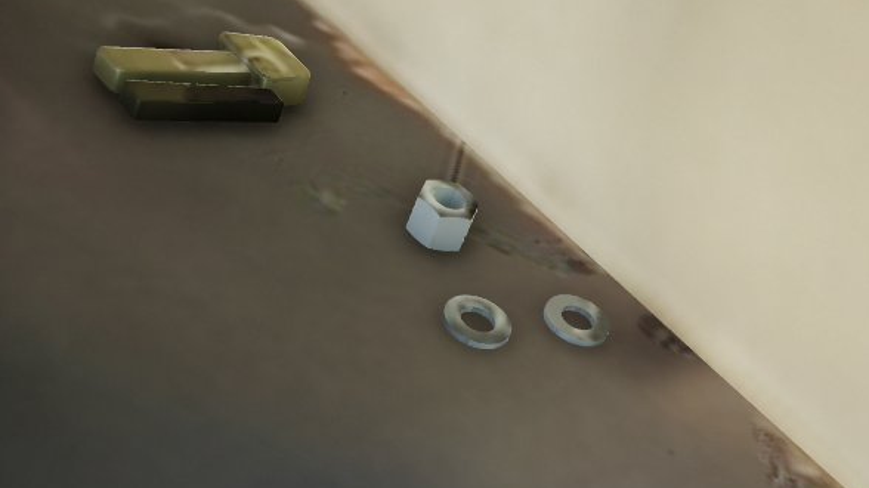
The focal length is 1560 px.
Q1. What would you say the width of the loose silver nut is?
A1. around 20 millimetres

Q2. What is the direct line distance between the loose silver nut located at 450,224 and the loose silver washer located at 597,318?
A2. around 59 millimetres

